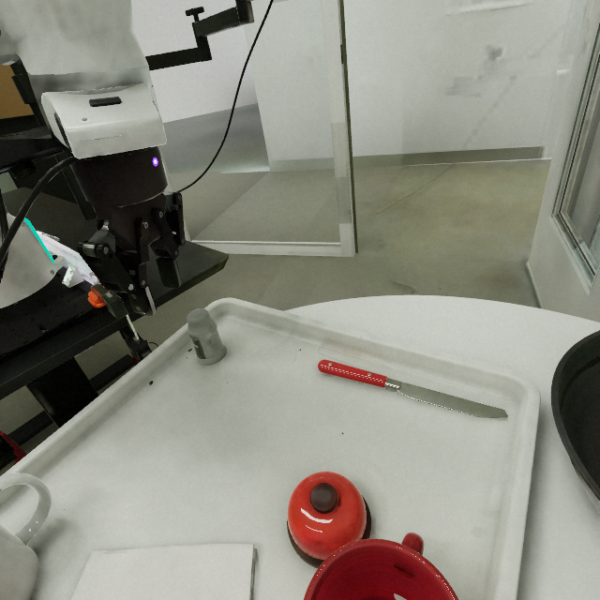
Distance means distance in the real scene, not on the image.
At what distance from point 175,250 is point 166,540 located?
28.2 cm

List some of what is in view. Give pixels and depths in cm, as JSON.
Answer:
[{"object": "grey shaker", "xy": [206, 337], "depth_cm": 49.2}, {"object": "red handled knife", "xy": [473, 409], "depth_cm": 39.8}]

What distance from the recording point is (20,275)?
1.776 ft

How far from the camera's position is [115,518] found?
1.170ft

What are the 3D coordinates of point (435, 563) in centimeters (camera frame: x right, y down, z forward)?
(10.4, 20.3, 29.3)

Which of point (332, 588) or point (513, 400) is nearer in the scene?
point (332, 588)

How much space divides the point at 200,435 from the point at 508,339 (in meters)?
0.394

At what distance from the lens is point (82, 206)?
0.889 meters

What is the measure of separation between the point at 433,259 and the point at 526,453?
6.051 ft

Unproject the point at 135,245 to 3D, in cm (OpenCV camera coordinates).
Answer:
(-15.6, -5.2, 36.2)

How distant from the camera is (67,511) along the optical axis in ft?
1.211

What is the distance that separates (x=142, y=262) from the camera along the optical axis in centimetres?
36.7

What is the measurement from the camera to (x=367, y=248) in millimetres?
2257

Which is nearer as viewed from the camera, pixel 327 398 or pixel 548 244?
pixel 327 398

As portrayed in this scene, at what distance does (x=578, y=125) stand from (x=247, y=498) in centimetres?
167.0

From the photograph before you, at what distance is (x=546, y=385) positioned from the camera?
421 mm

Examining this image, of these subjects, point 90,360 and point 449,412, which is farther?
point 90,360

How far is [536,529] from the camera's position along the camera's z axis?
308mm
